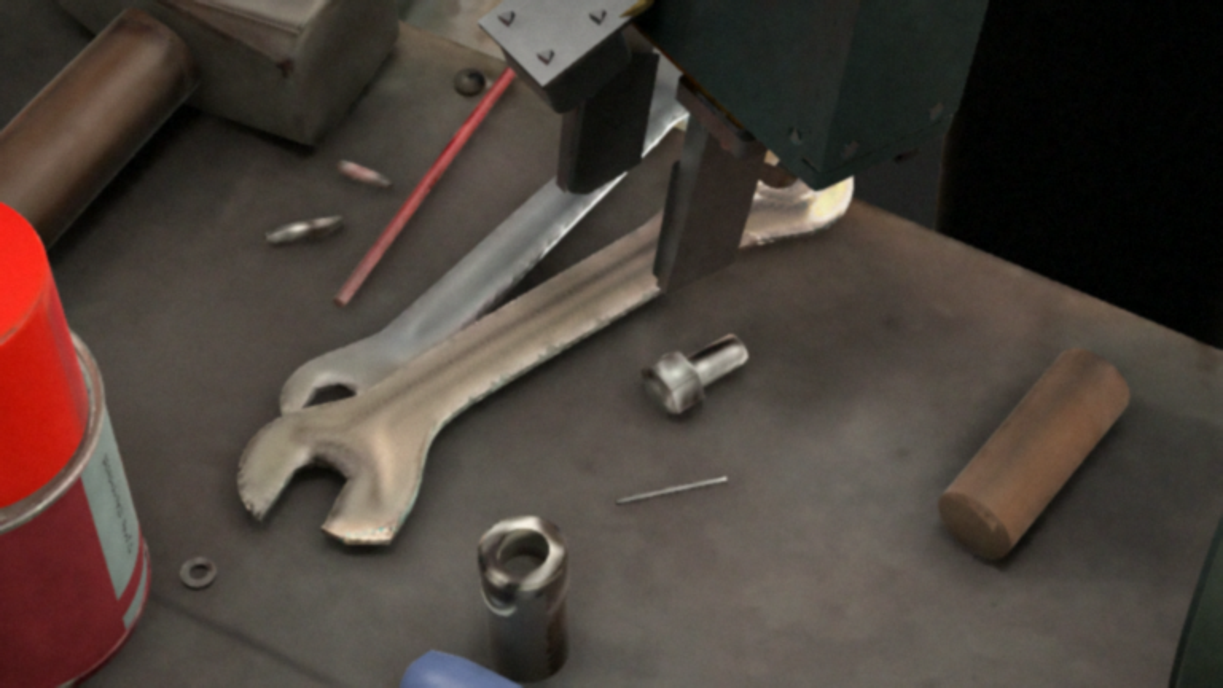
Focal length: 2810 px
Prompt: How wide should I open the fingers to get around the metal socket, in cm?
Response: 2.1 cm

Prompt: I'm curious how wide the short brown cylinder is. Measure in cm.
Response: 2.1 cm

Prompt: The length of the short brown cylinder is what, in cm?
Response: 6.2 cm

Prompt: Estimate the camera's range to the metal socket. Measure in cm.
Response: 68.1 cm

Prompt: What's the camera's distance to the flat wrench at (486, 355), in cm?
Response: 75.1 cm

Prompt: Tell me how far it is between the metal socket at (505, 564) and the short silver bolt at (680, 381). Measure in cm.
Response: 8.4 cm

